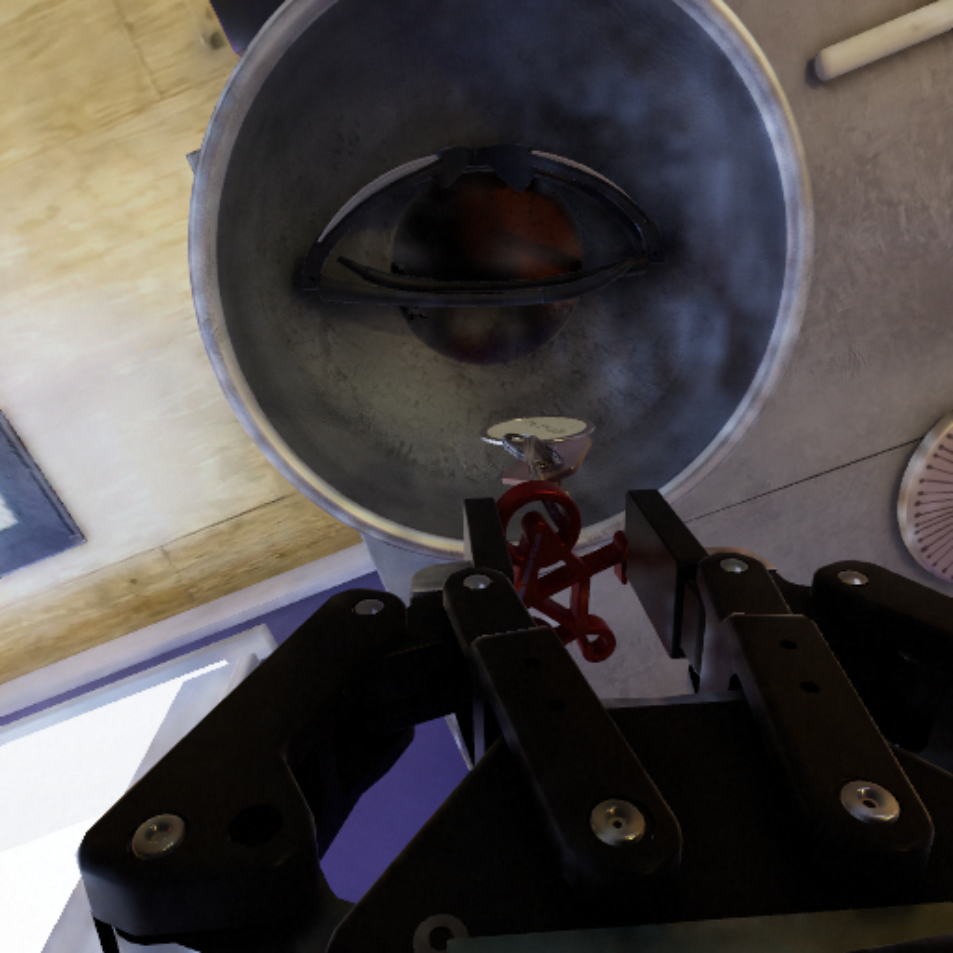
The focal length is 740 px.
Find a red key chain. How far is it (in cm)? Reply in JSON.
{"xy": [542, 468], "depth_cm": 18.3}
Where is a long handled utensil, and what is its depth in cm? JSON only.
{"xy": [851, 56], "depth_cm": 28.1}
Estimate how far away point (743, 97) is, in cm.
22.8
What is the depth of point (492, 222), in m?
0.298
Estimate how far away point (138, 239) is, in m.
0.991
